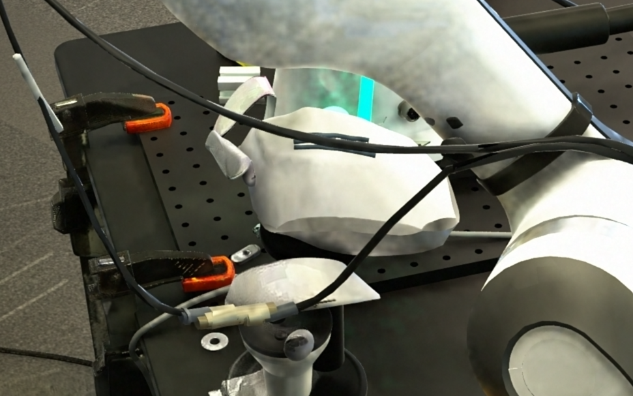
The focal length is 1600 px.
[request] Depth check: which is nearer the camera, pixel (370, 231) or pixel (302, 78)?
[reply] pixel (370, 231)
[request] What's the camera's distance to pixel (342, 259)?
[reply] around 102.0 centimetres
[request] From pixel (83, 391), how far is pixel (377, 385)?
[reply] around 117.3 centimetres
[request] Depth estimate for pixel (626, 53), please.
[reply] around 142.9 centimetres
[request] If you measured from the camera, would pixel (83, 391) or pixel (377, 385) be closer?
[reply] pixel (377, 385)
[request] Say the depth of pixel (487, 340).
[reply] around 71.3 centimetres
